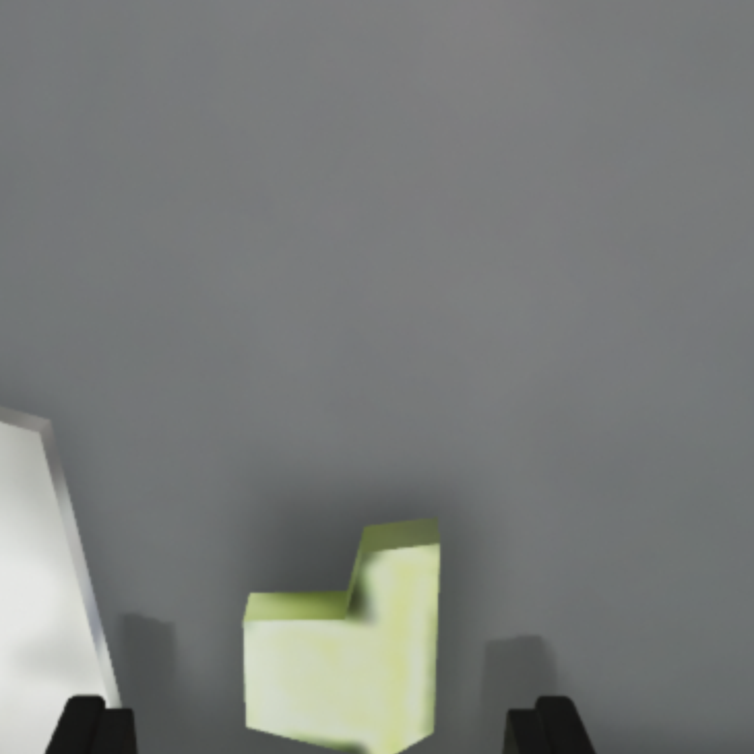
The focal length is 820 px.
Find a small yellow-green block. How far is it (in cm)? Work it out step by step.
Location: (366, 668)
Edge pixels: (246, 709), (433, 715)
Span in the image = √((433 - 246)² + (715 - 709)²) = 187 px
True span ≈ 2.4 cm
Depth = focal length × true span / span in the image = 820 × 2.4 / 187 = 10.5 cm
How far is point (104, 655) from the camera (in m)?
0.109
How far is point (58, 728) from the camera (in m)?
0.085
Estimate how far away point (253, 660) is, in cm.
10.2
